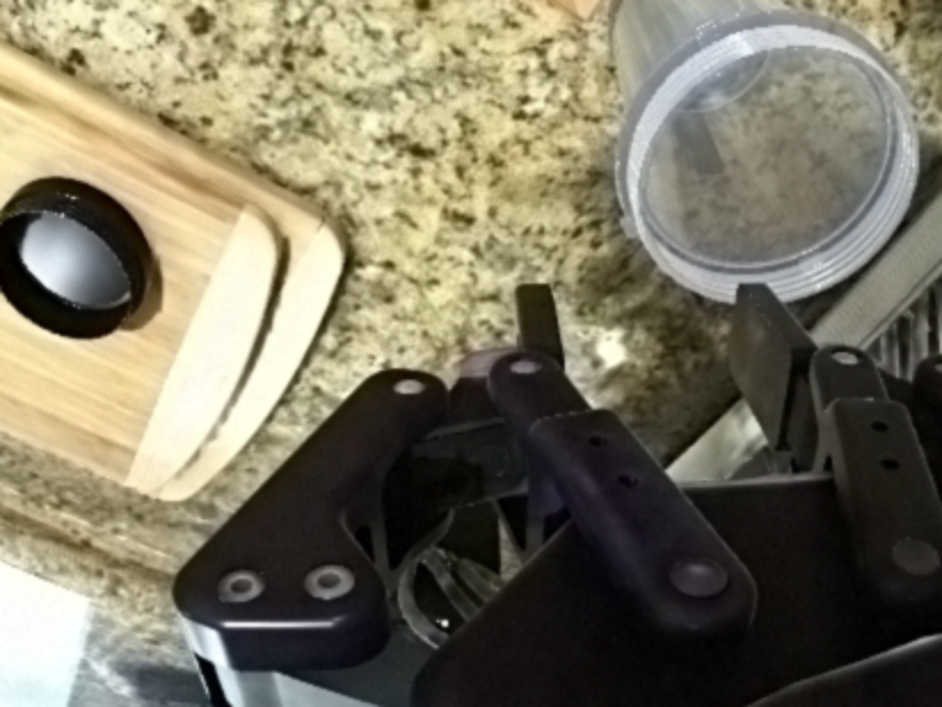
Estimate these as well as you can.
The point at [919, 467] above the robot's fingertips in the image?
No.
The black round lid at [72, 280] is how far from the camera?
0.41 metres.
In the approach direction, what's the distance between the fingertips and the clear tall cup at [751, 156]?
0.16 metres.
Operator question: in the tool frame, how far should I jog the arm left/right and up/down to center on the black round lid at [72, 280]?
0.28 metres to the left, then 0.08 metres down.
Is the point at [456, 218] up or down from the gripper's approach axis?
Down.
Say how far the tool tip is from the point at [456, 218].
0.27 metres.
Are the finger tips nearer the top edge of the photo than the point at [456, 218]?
No.
